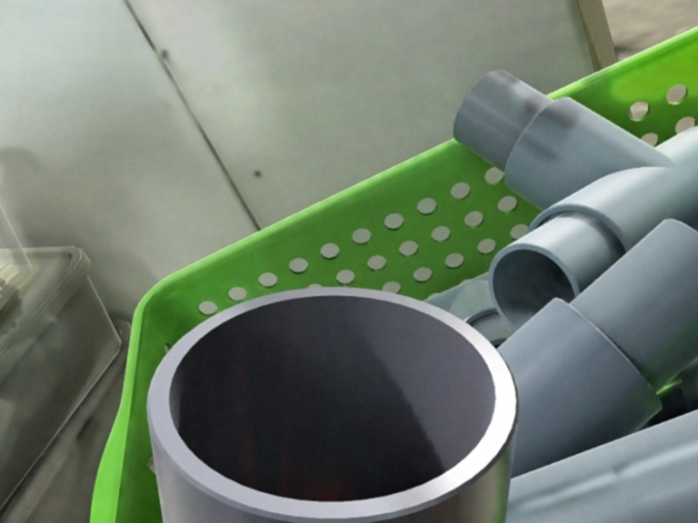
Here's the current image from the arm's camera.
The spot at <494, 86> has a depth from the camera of 12.5 inches.
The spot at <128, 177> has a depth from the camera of 18.7 inches.
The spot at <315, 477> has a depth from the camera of 3.8 inches.
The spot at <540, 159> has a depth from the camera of 11.9 inches.
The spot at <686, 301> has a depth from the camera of 8.5 inches.
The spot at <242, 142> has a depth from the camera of 17.1 inches.
